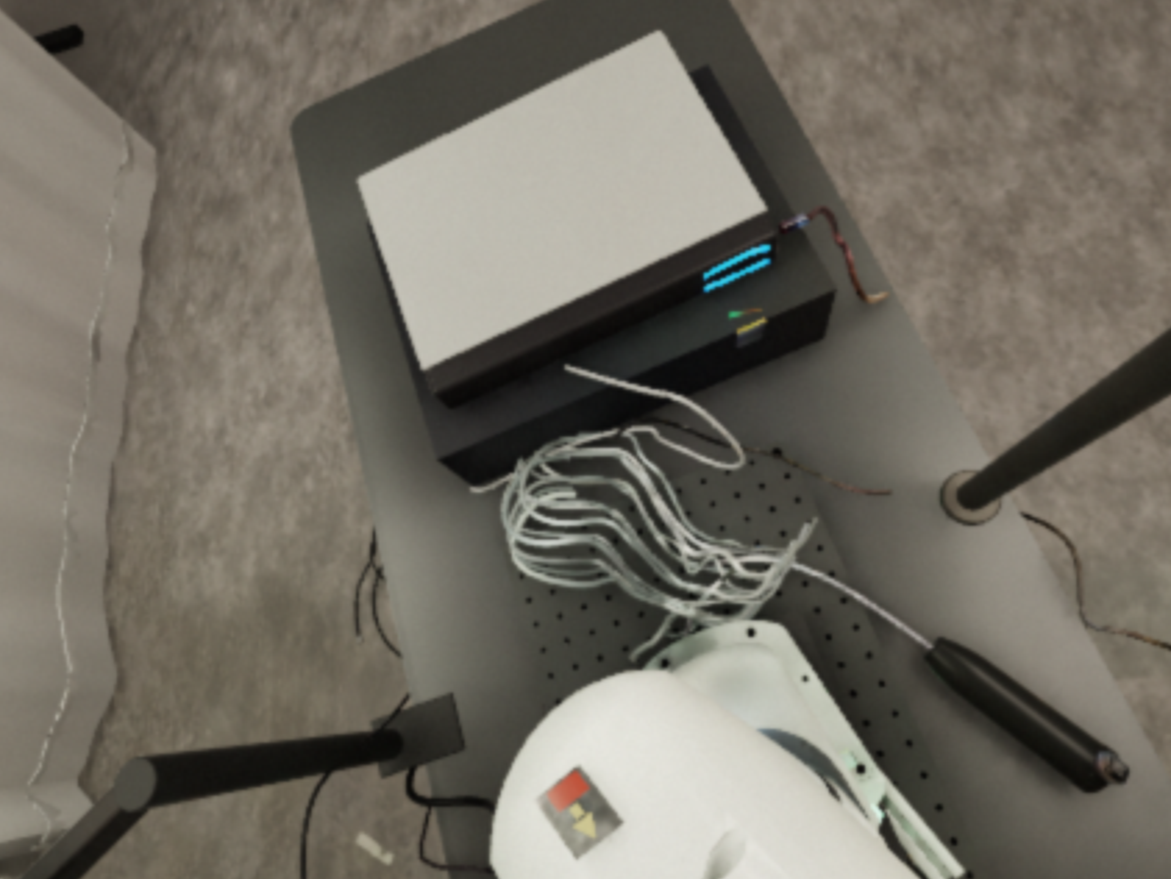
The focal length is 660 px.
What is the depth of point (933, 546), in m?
0.60
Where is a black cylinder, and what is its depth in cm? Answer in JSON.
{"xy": [952, 660], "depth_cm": 54.2}
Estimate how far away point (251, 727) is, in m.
1.60
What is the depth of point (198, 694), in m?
1.66
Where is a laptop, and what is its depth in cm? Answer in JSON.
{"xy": [549, 254], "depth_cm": 60.5}
